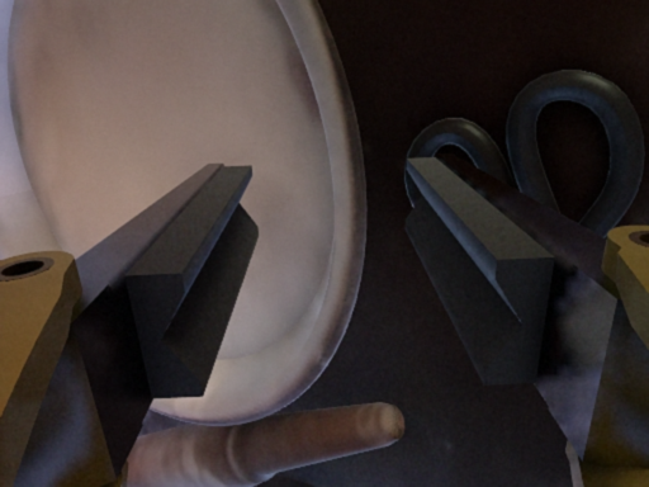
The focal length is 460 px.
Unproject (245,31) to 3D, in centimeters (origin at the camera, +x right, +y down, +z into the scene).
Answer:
(-2.3, -6.2, 13.5)

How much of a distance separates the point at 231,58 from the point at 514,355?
118mm

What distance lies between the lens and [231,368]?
187mm

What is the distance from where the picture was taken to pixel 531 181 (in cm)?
14.8

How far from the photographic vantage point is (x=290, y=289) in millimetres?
161

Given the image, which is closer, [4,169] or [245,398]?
[245,398]

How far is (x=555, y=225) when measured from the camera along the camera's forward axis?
0.224ft

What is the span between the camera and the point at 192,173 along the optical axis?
165 millimetres

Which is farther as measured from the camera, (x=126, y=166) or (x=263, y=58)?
(x=126, y=166)

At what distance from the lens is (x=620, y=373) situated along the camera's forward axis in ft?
0.163

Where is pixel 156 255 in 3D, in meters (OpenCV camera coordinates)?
(-0.024, 0.002, 0.066)

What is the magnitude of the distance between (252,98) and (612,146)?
0.108m

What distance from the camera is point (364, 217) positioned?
0.377ft

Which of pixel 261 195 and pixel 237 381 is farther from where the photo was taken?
pixel 237 381

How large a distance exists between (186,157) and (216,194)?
7.6 cm

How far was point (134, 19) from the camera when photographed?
0.154 metres

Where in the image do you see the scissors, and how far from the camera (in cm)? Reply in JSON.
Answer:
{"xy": [525, 168], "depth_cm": 14.7}

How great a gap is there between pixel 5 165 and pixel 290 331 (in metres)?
0.161
